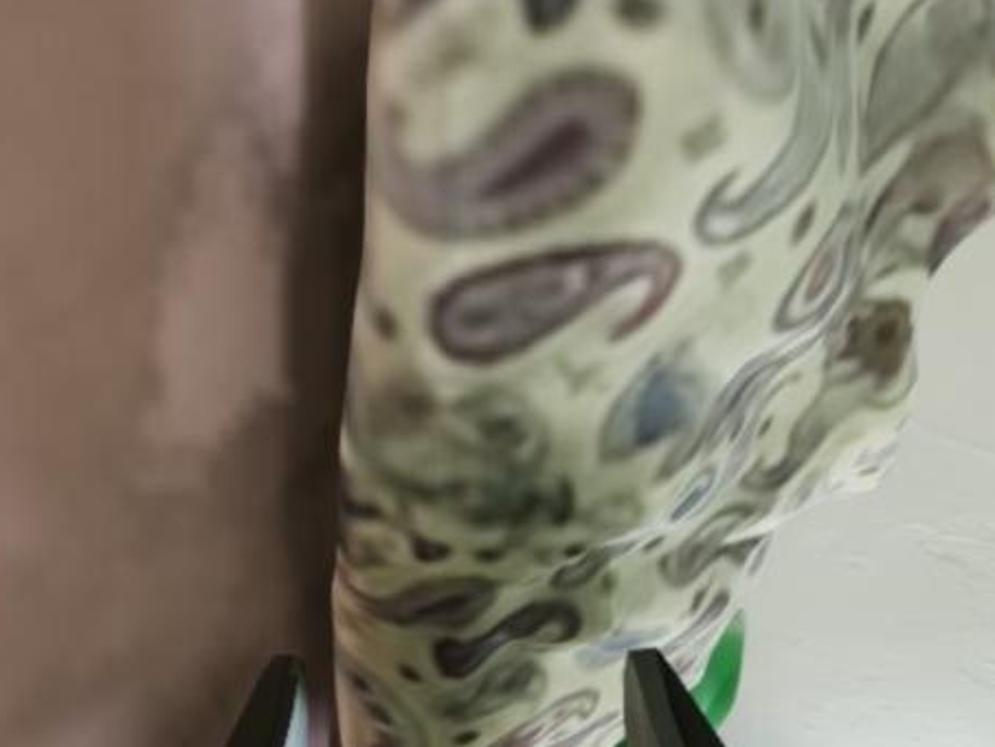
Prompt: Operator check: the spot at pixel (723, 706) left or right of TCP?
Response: right

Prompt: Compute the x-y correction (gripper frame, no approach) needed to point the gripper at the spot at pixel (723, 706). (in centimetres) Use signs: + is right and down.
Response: (11.2, 16.2)

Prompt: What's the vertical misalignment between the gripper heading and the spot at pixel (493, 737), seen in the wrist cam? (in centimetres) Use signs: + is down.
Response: 1.9

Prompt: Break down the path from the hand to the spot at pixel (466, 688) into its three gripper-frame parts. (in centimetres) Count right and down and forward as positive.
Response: (0.0, -0.1, 0.6)

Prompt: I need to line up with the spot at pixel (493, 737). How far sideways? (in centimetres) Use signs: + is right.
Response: 0.5

